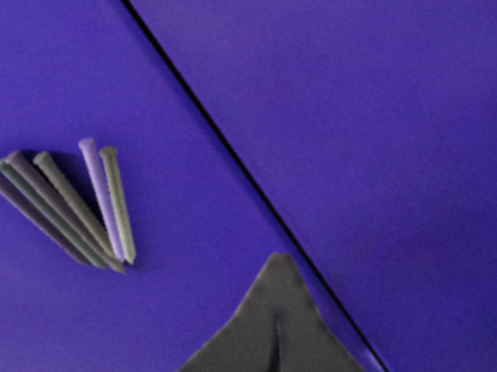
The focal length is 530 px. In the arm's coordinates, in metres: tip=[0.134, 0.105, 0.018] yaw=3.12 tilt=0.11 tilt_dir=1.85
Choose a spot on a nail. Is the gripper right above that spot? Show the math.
Nail: pixel (108, 153)
Going straight down, the gripper lands at: (280, 148)
Offset right in the image ~ -0.052 m
Offset up in the image ~ 0.001 m
Image right, in the arm's axes = (cos(yaw), sin(yaw)) = (cos(3.12), sin(3.12)) = (-1.000, 0.022)
Image up, in the arm's axes = (-sin(yaw), cos(yaw)) = (-0.022, -1.000)
Move = offset right * image right + offset up * image up = -0.052 * (-1.000, 0.022) + 0.001 * (-0.022, -1.000) = (0.052, -0.002) m
Goal = tip + move = (0.134, 0.105) + (0.052, -0.002) = (0.186, 0.103) m
Length of the move = sqrt(0.052**2 + (-0.002)**2) = 0.052 m
Lined up (within 0.02 m)? 0.052 >= 0.02, so no
